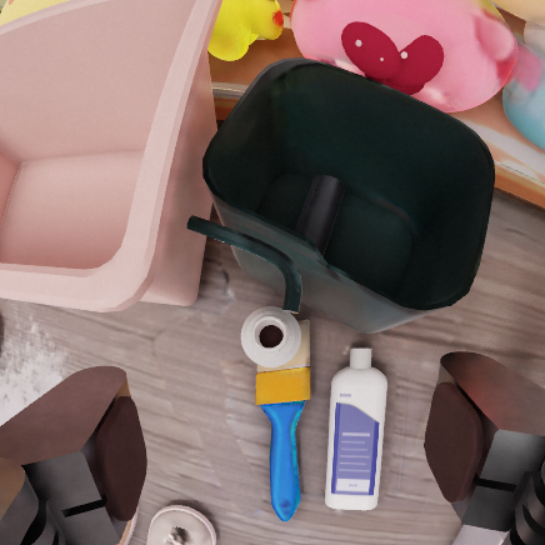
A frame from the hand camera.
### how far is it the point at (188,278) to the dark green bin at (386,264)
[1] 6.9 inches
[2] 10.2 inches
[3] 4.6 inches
[1] 6.9 inches

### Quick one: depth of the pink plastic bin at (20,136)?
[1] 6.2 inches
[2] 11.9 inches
[2] 11.9 inches

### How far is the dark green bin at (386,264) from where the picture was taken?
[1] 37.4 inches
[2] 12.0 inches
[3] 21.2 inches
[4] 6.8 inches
[2] 12.0 inches

